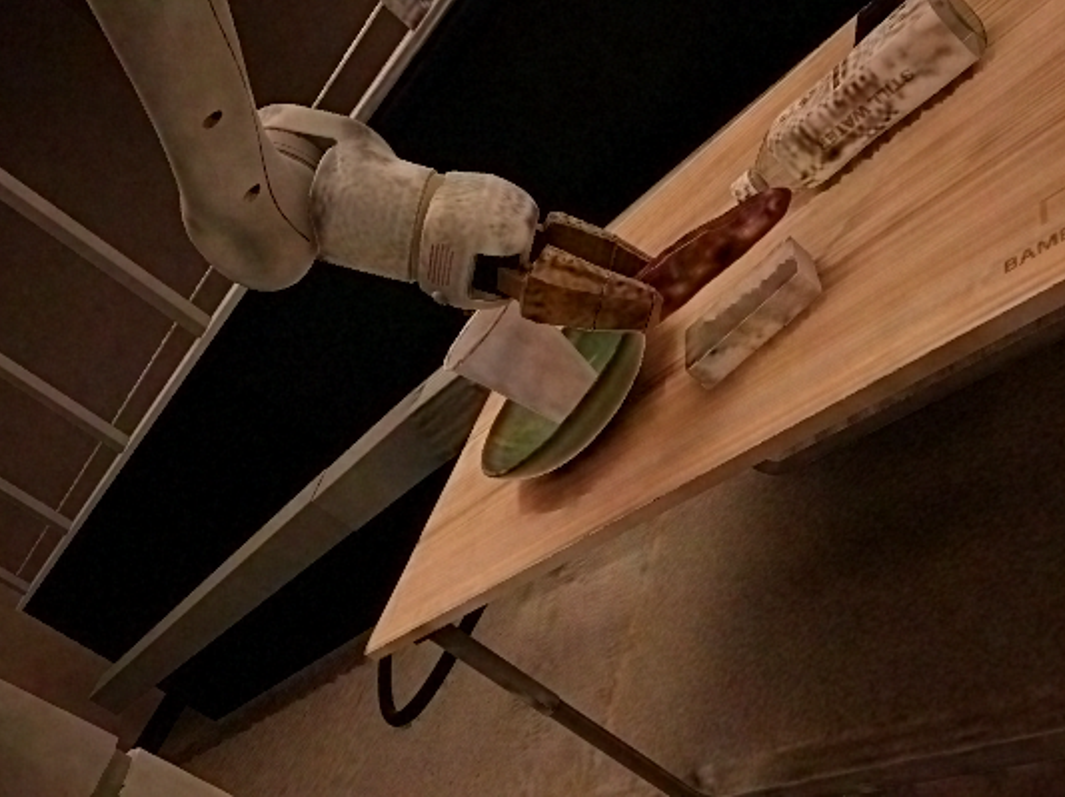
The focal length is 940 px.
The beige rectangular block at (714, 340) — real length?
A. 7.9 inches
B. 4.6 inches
B
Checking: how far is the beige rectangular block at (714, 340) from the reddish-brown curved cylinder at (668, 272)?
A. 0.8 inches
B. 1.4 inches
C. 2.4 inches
C
